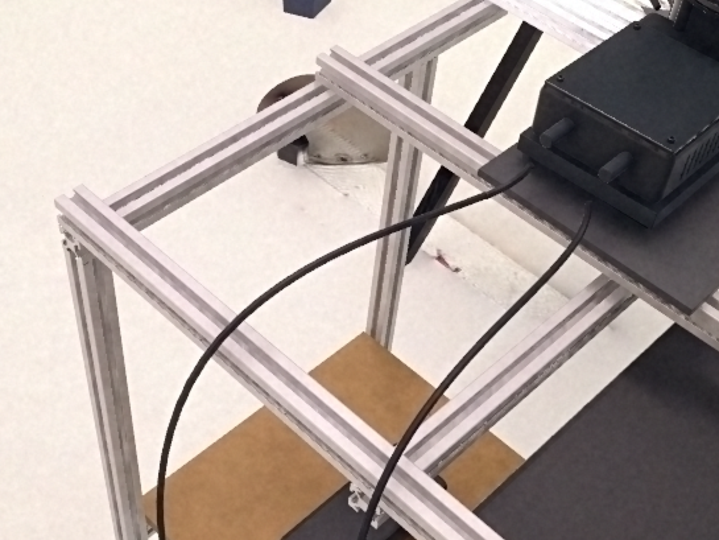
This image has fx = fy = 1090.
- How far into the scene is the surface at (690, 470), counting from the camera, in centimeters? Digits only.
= 59.4
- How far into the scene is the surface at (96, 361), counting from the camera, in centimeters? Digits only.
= 70.9
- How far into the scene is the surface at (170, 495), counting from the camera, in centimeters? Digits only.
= 89.8
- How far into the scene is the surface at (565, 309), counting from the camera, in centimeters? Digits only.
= 62.1
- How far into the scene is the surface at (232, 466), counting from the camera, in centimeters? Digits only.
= 92.2
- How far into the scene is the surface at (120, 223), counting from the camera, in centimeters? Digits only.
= 61.2
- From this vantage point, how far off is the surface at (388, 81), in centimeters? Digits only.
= 72.0
